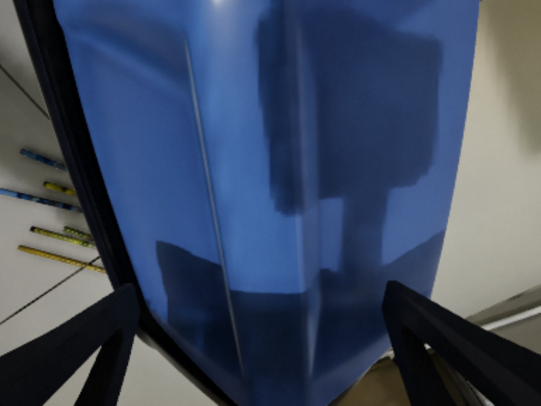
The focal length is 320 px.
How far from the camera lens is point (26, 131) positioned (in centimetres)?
35.8

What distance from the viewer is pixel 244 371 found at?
4.09 inches

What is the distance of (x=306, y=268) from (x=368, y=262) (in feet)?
0.134

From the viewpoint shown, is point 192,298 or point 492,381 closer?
point 492,381

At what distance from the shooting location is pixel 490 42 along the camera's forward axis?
1.169ft

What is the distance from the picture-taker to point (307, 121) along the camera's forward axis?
76 millimetres

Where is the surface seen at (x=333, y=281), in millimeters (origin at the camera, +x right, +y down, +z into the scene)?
(21, 27, 111)

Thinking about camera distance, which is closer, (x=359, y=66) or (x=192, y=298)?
(x=359, y=66)

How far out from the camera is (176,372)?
0.539 meters

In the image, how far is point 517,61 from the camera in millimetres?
366

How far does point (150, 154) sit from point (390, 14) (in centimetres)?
8.2

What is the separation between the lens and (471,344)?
73mm

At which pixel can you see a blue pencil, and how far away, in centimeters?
[23, 151], 36.1 centimeters

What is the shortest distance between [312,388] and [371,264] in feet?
0.155

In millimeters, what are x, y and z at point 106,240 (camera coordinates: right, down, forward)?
(-79, 18, 147)

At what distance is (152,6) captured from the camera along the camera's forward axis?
0.066 m

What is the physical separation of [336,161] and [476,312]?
0.553 meters

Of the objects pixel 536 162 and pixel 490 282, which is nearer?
pixel 536 162
